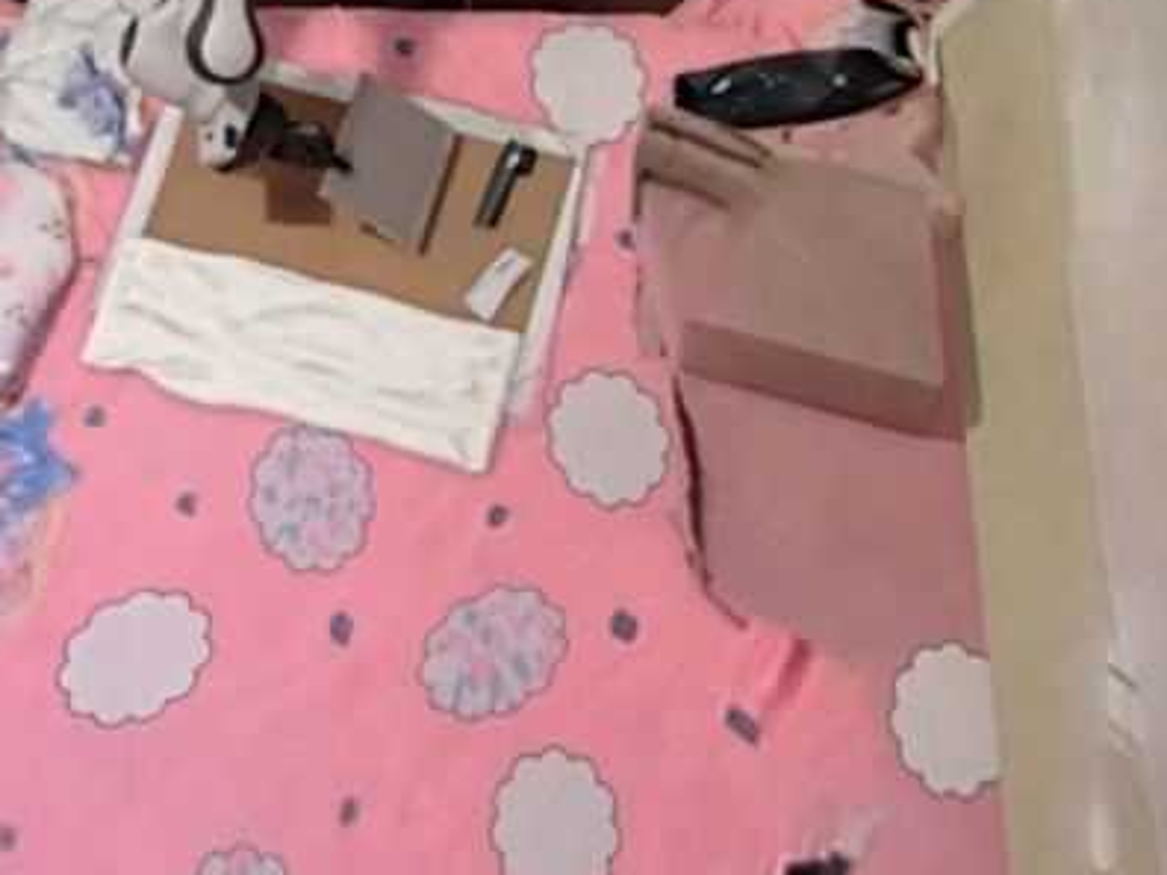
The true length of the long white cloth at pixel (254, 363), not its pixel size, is 60cm.
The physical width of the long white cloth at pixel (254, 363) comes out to 21cm.
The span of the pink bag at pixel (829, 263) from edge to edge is 46cm.
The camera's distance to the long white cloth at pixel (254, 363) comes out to 247cm.
